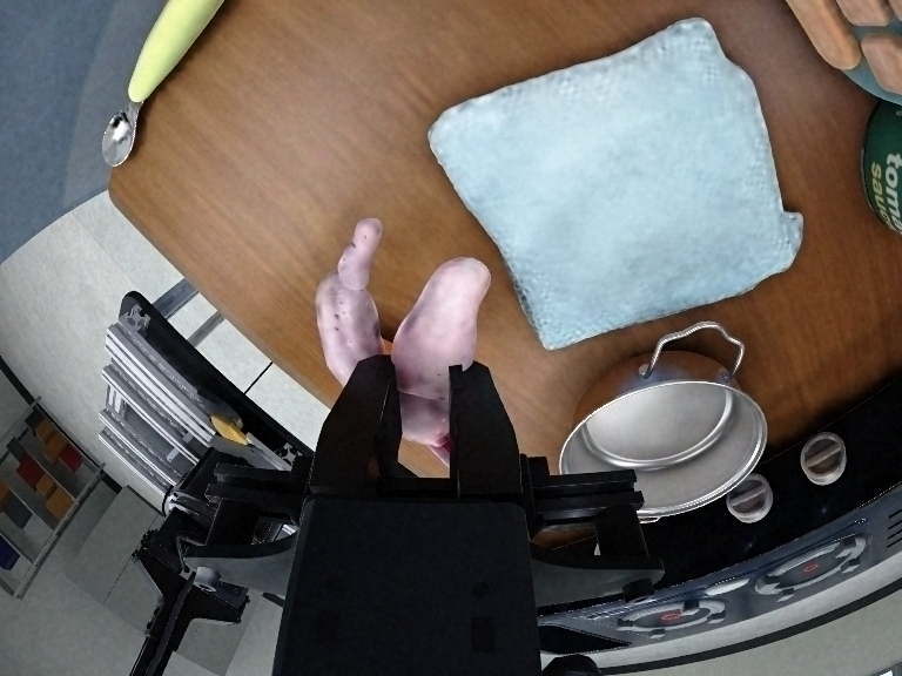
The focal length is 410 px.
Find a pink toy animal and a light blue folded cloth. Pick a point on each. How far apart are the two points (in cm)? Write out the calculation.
Pink toy animal: pixel (446, 292), depth ≈ 9.9 cm
Light blue folded cloth: pixel (619, 144), depth ≈ 11.9 cm
Offset in the image plane ≈ 7.8 cm
Depth offset = 11.9 - 9.9 = 2.0 cm
Total distance = sqrt(offset in the image plane^2 + depth offset^2) = sqrt(7.8^2 + 2.0^2) = 8.1 cm
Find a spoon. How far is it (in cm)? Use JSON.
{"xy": [152, 66], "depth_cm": 11.9}
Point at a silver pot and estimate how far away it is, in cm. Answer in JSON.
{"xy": [668, 446], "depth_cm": 20.4}
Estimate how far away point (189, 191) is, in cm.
17.5
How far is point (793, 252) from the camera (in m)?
0.121
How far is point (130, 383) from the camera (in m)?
0.329
